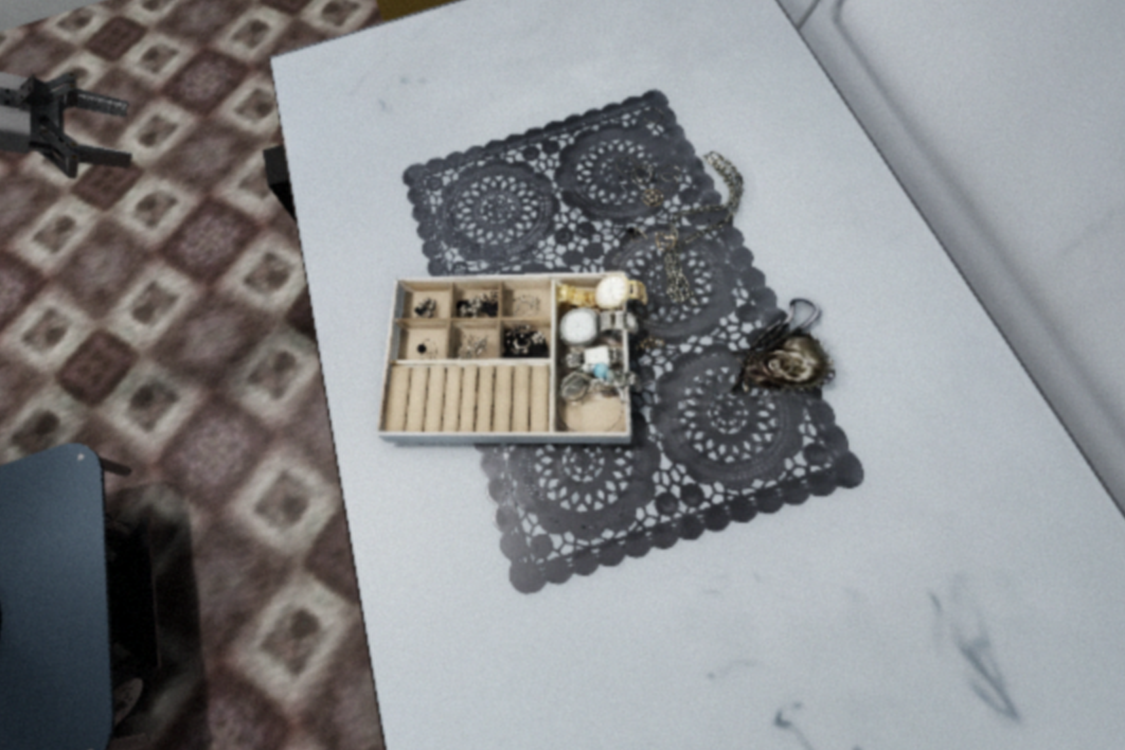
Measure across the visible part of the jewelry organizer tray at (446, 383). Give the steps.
True size ≈ 16.0 cm
Edge pixels: (503, 274), (503, 443)
Apparent size = 443 − 274 = 169 px
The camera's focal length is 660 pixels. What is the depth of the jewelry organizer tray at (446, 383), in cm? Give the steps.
Distance from the camera = focal length × true size / apparent size = 660 × 16.0 / 169 = 62.5 cm
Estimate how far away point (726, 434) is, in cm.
56.7
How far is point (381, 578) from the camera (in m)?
0.551
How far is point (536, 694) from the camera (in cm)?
50.4
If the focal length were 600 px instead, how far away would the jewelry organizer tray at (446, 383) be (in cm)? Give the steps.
Distance from the camera = focal length × true size / apparent size = 600 × 16.0 / 169 = 56.8 cm
